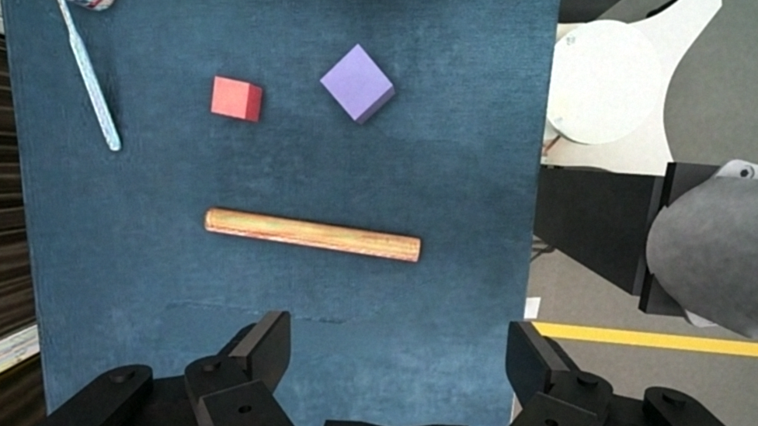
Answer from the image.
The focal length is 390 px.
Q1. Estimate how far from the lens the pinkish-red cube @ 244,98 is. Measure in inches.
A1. 15.6 in, roughly.

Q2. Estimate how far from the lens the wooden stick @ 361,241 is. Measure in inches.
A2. 16.8 in, roughly.

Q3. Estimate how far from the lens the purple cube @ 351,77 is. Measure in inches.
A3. 14.7 in, roughly.

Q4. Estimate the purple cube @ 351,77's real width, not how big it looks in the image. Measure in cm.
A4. Looks like 5.0 cm.

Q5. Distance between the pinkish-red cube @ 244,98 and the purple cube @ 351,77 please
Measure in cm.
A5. Straight line: 11.3 cm.

